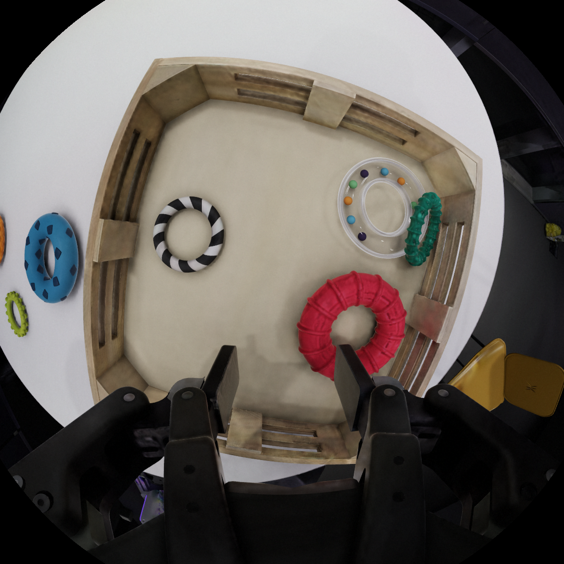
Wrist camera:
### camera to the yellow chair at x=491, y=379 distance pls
About 592 millimeters.

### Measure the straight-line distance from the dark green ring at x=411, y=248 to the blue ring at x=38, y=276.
~360 millimeters

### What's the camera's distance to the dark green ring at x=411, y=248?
Approximately 149 millimeters.

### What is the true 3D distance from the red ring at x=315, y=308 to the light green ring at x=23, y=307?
They're about 377 millimeters apart.

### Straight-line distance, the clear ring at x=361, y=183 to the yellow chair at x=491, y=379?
Around 1016 millimeters, point to point.

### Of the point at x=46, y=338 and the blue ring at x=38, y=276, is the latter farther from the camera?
No

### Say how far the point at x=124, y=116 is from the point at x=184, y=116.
About 62 millimeters, straight-line.

